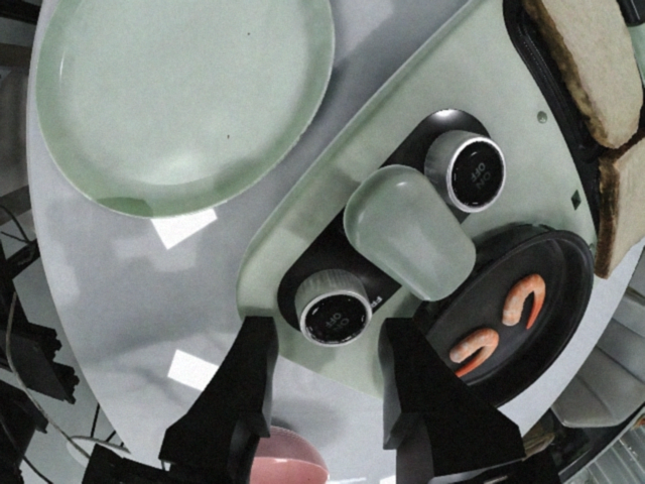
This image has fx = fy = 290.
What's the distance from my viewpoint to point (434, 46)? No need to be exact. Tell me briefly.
Point (434, 46) appears at a camera distance of 10 centimeters.
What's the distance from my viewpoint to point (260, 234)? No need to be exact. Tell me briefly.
Point (260, 234) appears at a camera distance of 13 centimeters.
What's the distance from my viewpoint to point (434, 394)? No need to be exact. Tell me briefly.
Point (434, 394) appears at a camera distance of 8 centimeters.
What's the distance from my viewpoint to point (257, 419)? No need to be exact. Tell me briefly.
Point (257, 419) appears at a camera distance of 8 centimeters.
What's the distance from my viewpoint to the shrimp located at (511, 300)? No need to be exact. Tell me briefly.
The shrimp located at (511, 300) appears at a camera distance of 17 centimeters.
